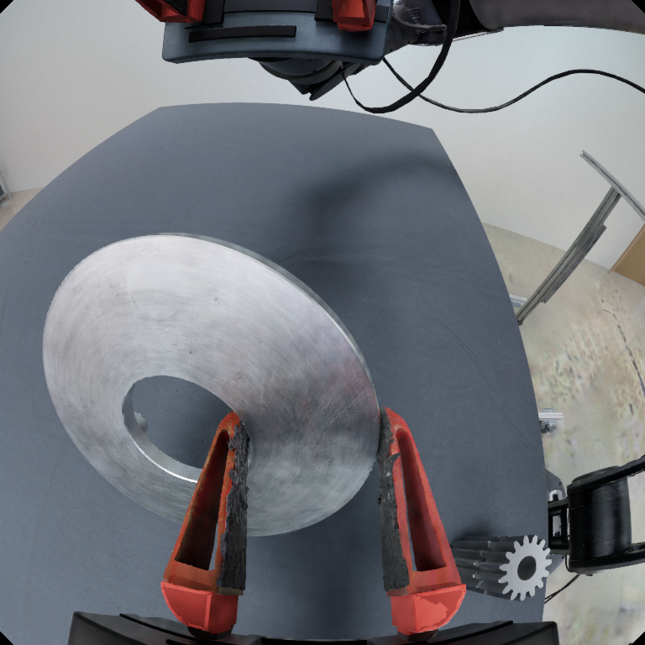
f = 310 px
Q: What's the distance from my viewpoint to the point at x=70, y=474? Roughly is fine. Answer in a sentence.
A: The estimated depth of the point at x=70, y=474 from the camera is 17 cm.
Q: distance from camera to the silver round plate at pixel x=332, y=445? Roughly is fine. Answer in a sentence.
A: Looking through the camera, the silver round plate at pixel x=332, y=445 is about 10 cm away.
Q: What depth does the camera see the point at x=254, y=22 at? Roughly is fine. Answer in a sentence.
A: By my estimate, the point at x=254, y=22 is 9 cm from the camera.
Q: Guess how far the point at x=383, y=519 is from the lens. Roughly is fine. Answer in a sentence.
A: The picture puts the point at x=383, y=519 at a depth of 8 cm.
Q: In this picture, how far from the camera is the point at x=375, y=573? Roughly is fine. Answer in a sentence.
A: The distance from the camera to the point at x=375, y=573 is 17 cm.
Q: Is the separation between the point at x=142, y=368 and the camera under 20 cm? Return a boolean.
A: True
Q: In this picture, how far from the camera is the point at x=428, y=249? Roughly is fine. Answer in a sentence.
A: The estimated depth of the point at x=428, y=249 from the camera is 38 cm.
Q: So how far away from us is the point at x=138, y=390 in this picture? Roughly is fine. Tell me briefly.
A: The point at x=138, y=390 sits 23 cm from the camera.
